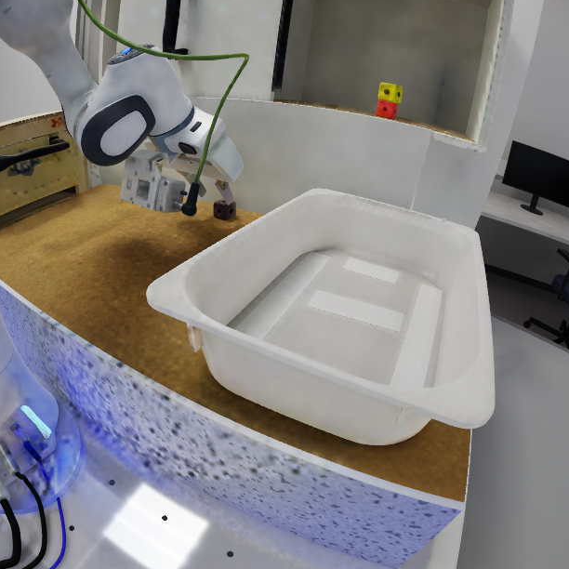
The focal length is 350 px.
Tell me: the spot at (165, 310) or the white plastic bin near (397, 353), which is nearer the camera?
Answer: spot at (165, 310)
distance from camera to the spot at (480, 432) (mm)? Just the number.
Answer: 492
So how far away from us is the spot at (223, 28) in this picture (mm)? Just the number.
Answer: 580
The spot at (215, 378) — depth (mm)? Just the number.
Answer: 343
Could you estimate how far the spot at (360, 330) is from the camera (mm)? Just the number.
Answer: 419
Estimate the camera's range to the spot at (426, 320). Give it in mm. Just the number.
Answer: 443
